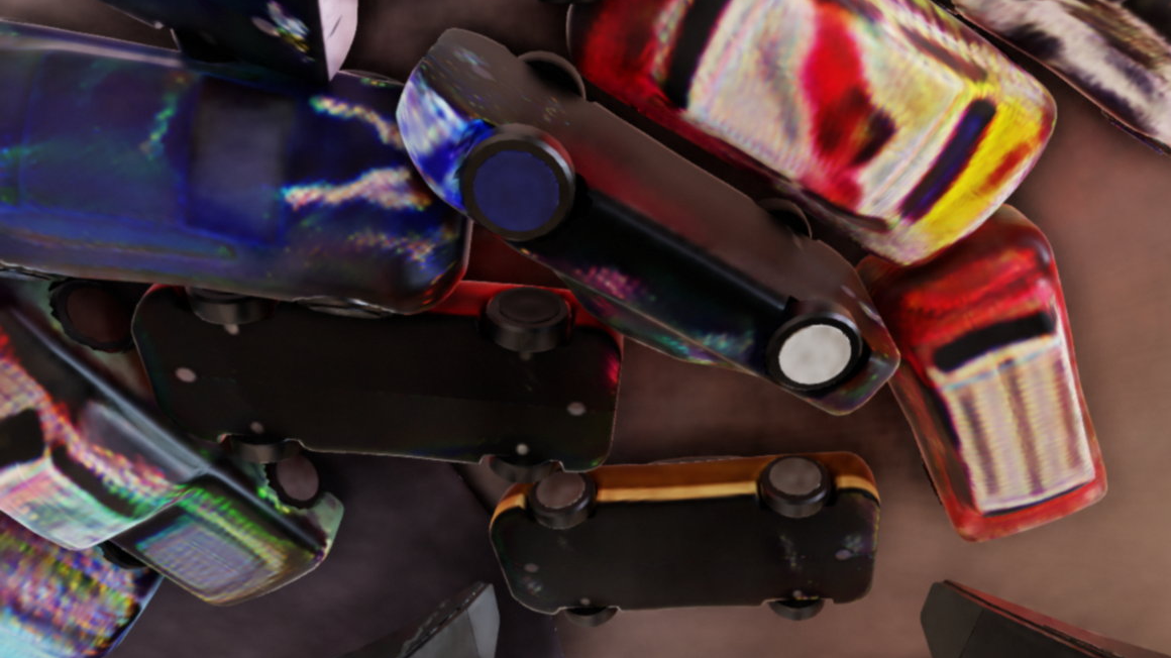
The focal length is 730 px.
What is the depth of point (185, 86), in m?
0.08
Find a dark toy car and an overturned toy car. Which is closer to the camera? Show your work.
Dark toy car: at (733, 263), depth ≈ 8.4 cm
Overturned toy car: at (706, 539), depth ≈ 12.9 cm
Comparison: 8.4 < 12.9
Answer: dark toy car
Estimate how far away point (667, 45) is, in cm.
7.9
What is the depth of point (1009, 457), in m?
0.11
